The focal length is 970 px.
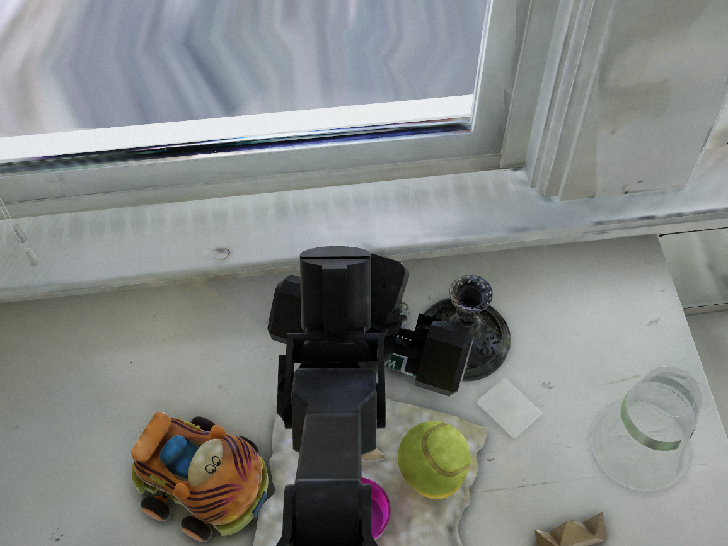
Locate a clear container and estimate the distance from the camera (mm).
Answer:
(640, 436), 835 mm

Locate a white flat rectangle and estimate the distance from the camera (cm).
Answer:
[510, 417], 92.2 cm

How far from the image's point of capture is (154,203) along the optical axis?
0.972 m

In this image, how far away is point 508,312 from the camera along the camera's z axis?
986 mm

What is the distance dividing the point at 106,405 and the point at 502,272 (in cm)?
42.2

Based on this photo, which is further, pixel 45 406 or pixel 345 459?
pixel 45 406

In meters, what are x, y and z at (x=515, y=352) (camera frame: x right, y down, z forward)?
(0.150, 0.079, 0.962)

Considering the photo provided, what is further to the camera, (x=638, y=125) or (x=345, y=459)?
(x=638, y=125)

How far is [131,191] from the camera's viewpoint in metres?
0.955

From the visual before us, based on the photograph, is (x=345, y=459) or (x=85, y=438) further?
(x=85, y=438)

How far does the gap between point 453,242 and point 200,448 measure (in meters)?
0.314

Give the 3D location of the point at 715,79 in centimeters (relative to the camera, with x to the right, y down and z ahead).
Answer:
(30.6, -16.9, 84.4)

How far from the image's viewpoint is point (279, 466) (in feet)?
2.883

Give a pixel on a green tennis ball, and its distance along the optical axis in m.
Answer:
[430, 461], 0.807 m

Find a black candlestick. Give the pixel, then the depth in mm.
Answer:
(470, 301), 923 mm

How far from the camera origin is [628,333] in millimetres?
973

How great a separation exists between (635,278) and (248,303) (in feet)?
1.319

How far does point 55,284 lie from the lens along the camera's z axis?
92.2 centimetres

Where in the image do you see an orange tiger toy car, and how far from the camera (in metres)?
[166,454], 0.847 metres

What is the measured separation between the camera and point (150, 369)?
0.953m

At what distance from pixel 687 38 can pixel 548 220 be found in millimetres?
231

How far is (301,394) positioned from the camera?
69.1 centimetres
